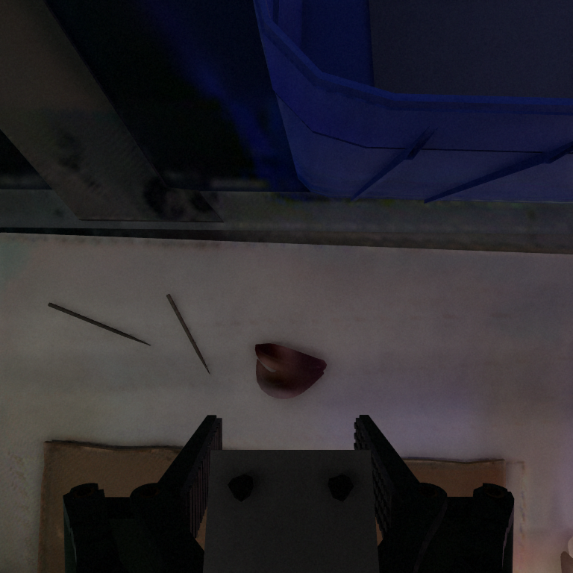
(1) Compute the norm of the vector from the toothpick at column 66, row 312 to the blue crate at column 306, row 50. Give it in inches. Just the number.
Solution: 9.8
(2) what depth is the blue crate at column 306, row 50 at
Give it in inches. Just the number.
Solution: 11.0
(3) In this picture, how far from the camera is the toothpick at column 66, row 312, in inches? Just the number.
Solution: 10.8
(4) Determine whether the point at column 66, row 198 is positioned farther from the camera than the point at column 479, row 142.
Solution: Yes
(5) Say how far the point at column 479, row 142 is from the point at column 335, row 299. Give it in inches. Just the number.
Solution: 6.1
(6) how far apart the point at column 351, row 547 and the point at column 119, row 298
Give it in inches. Just the number.
Solution: 9.9
(7) which is nearer, the point at column 351, row 547 or the point at column 335, row 299
Solution: point at column 351, row 547
